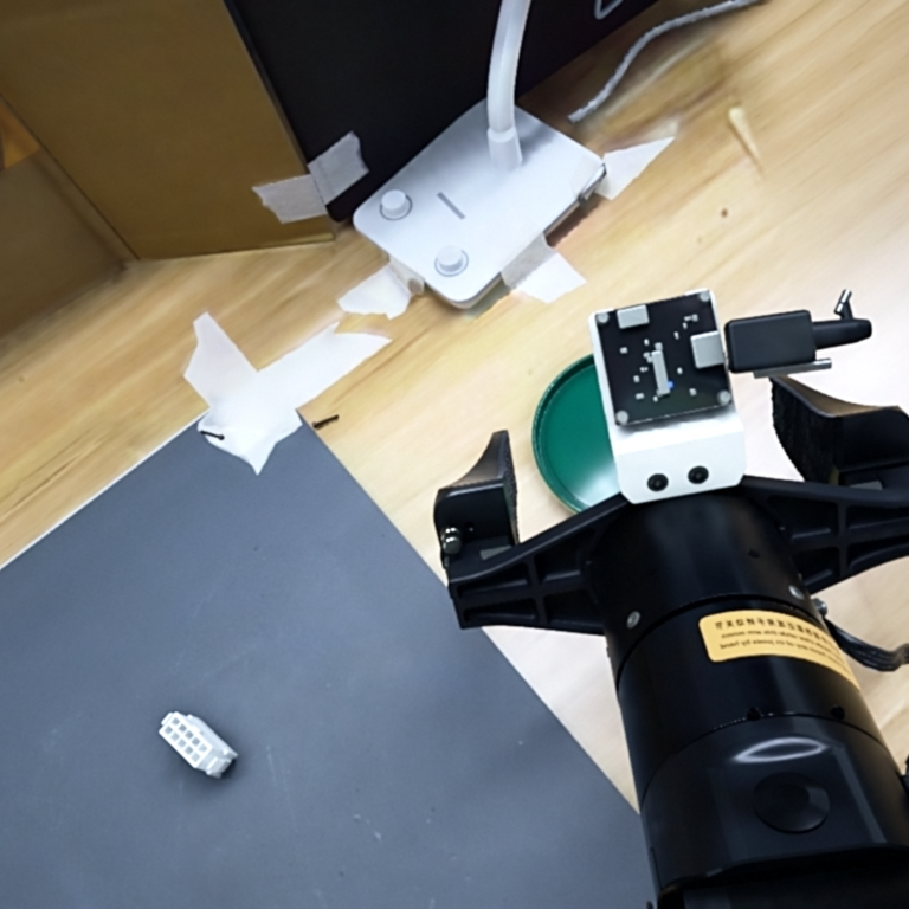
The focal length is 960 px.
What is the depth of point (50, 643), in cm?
43.8
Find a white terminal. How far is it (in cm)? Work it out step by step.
Location: (189, 745)
Edges: (168, 715), (224, 769)
Apparent span = sqrt((224 - 168)**2 + (769 - 715)**2) = 78 px
Actual span ~ 3.2 cm
Depth = focal length * actual span / apparent span = 960 * 3.2 / 78 = 39.4 cm
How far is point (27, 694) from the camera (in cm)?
42.9
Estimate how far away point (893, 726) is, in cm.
36.0
